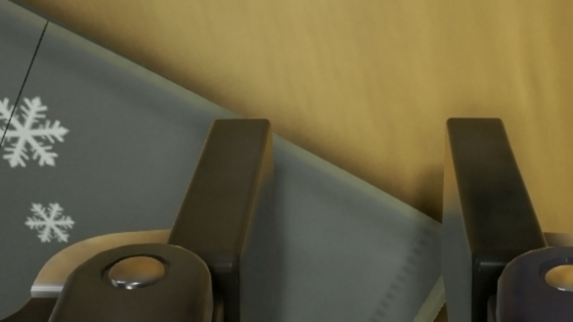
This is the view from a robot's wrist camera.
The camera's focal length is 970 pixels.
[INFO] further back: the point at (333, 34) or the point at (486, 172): point at (333, 34)
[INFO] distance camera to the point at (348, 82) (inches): 6
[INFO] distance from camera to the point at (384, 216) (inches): 6
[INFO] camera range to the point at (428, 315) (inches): 6
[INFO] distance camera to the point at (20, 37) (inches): 6
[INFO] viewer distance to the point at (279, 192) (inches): 6
